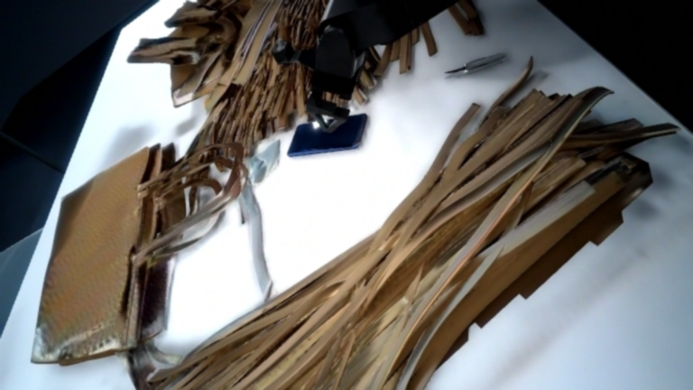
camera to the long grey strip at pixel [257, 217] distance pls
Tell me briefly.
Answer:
Depth: 77.2 centimeters.
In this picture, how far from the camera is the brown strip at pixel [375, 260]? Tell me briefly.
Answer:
Roughly 52.0 centimeters from the viewpoint.
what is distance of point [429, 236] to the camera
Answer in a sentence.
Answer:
Point [429, 236] sits about 51.2 centimeters away.
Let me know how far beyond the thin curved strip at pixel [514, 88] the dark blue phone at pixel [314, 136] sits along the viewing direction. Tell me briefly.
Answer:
Around 17.5 centimeters deeper.
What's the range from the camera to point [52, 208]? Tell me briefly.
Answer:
About 126.3 centimeters.
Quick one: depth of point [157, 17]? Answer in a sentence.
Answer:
Point [157, 17] sits about 185.7 centimeters away.
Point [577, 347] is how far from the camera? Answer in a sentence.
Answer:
That's 42.1 centimeters.
